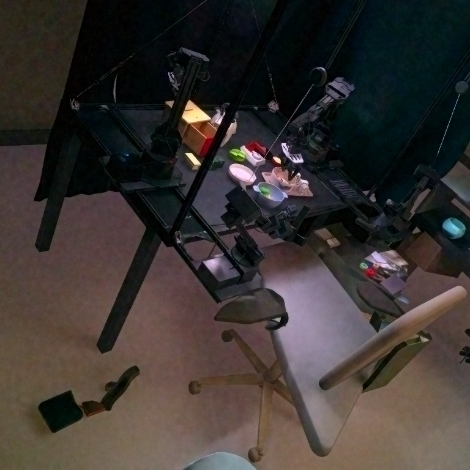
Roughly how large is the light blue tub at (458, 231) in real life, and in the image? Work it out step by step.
Real size ≈ 11.0 cm
Edges: (443, 221), (462, 235)
Apparent size = √((462 − 443)² + (235 − 221)²) = 24 px
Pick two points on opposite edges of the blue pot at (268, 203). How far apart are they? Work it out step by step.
Real size ≈ 12.5 cm
Edges: (254, 185), (279, 203)
Apparent size = √((279 − 254)² + (203 − 185)²) = 31 px
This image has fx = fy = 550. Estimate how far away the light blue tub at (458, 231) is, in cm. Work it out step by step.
Distance = focal length × real size / apparent size = 550 × 11.0 / 24 = 252.1 cm
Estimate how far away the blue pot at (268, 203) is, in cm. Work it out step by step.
Distance = focal length × real size / apparent size = 550 × 12.5 / 31 = 221.8 cm
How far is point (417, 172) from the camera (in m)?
2.168
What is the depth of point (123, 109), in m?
2.286
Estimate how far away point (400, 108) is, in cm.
244.2
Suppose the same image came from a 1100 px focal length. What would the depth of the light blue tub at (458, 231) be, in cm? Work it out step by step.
Distance = focal length × real size / apparent size = 1100 × 11.0 / 24 = 504.2 cm
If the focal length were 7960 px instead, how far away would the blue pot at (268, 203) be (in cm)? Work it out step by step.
Distance = focal length × real size / apparent size = 7960 × 12.5 / 31 = 3209.7 cm
